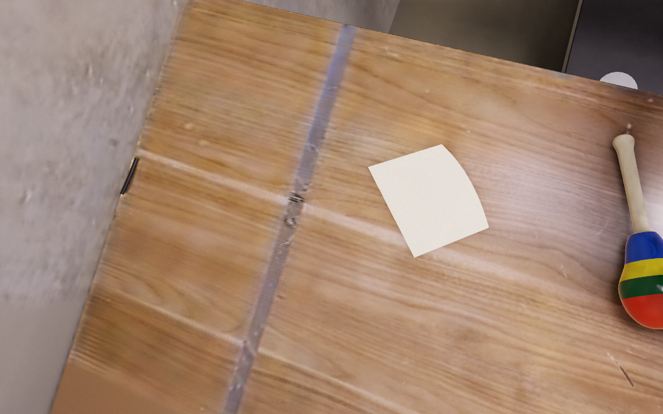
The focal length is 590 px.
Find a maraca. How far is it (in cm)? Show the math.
Pixel: (632, 286)
Edges: (636, 165), (643, 325)
Size in pixels = sqrt((643 - 636)**2 + (325 - 165)**2) = 160 px
Real size ~ 15.5 cm
Distance from the camera = focal length * real size / size in pixels = 590 * 15.5 / 160 = 57.2 cm
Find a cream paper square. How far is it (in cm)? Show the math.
Pixel: (439, 220)
Edges: (411, 153), (448, 243)
Size in pixels = sqrt((448 - 411)**2 + (243 - 153)**2) = 97 px
Real size ~ 10.7 cm
Distance from the camera = focal length * real size / size in pixels = 590 * 10.7 / 97 = 65.1 cm
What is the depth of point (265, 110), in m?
0.706
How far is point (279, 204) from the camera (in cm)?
68.9
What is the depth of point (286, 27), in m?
0.710
